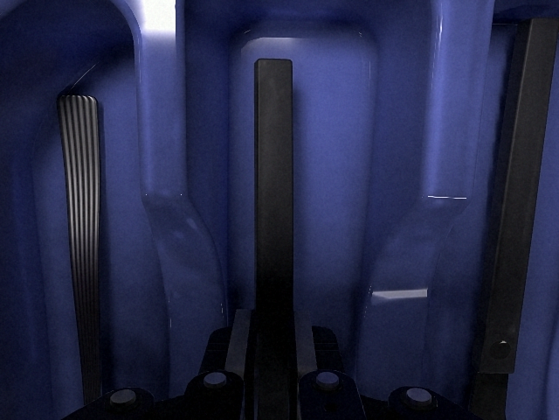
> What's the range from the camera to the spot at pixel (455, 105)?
4.3 inches
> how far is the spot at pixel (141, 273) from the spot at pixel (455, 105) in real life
4.6 inches
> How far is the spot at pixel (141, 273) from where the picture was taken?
6.5 inches
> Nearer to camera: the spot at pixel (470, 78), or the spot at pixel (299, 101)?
the spot at pixel (470, 78)
